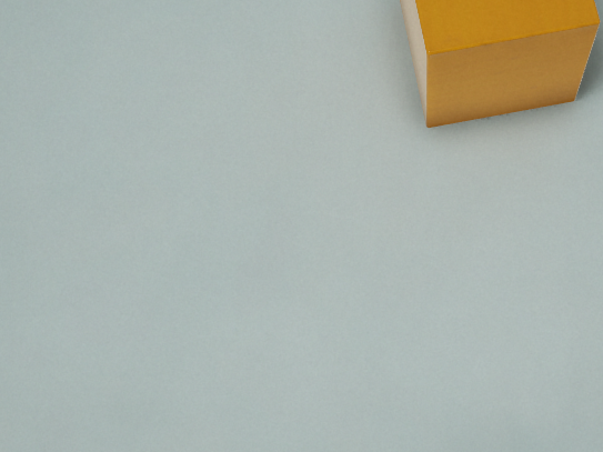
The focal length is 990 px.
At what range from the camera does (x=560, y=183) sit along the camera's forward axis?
0.817ft

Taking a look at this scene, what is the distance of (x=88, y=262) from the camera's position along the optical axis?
0.843 ft

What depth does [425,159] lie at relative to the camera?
25.6cm

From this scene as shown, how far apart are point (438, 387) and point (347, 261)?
0.04 m

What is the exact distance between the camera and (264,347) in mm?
244

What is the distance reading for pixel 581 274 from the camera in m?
0.24

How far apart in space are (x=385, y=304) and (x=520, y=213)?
41 millimetres

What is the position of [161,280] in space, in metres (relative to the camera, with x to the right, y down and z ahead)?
(-0.035, 0.014, 0.253)

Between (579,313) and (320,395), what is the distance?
0.07m

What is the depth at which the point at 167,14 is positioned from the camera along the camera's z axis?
0.913 feet

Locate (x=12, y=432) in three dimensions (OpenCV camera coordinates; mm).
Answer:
(-70, 50, 245)

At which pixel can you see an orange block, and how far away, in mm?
[492,20], 222 mm

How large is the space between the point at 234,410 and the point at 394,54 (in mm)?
102

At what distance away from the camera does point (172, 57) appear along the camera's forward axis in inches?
10.78

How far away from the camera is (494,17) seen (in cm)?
22.2
